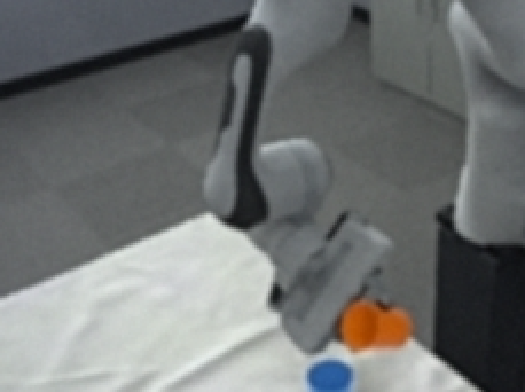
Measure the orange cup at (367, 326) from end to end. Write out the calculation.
Physical size ~ 9.1 cm
Opposite edges: (342, 326), (410, 326)
Size in pixels = 410 - 342 = 68 px
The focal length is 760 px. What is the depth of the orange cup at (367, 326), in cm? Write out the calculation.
Depth = focal length * physical size / size in pixels = 760 * 9.1 / 68 = 101.7 cm
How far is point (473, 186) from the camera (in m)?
1.24
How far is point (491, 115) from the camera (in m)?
1.15
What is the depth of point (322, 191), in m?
1.02
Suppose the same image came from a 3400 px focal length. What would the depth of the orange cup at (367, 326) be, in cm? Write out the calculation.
Depth = focal length * physical size / size in pixels = 3400 * 9.1 / 68 = 455.0 cm
